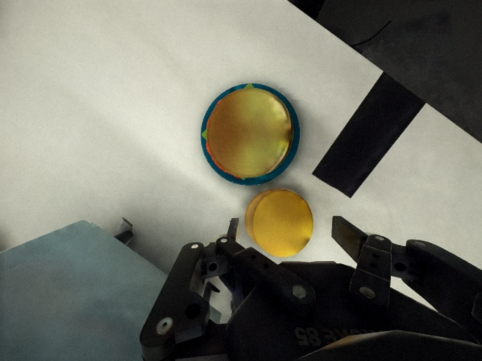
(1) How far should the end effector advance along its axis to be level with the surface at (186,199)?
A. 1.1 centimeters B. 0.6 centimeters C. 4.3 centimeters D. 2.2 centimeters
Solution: D
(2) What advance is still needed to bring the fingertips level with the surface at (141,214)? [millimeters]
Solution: 24 millimeters
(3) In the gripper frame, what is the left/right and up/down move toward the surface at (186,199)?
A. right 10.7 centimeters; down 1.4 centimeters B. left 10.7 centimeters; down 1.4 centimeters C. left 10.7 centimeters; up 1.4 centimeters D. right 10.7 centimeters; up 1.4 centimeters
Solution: C
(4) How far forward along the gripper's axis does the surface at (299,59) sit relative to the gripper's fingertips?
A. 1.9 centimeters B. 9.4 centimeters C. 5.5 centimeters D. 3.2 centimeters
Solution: A
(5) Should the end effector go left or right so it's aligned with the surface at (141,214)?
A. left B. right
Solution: A
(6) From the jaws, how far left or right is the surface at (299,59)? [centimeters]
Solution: right 1.3 centimeters
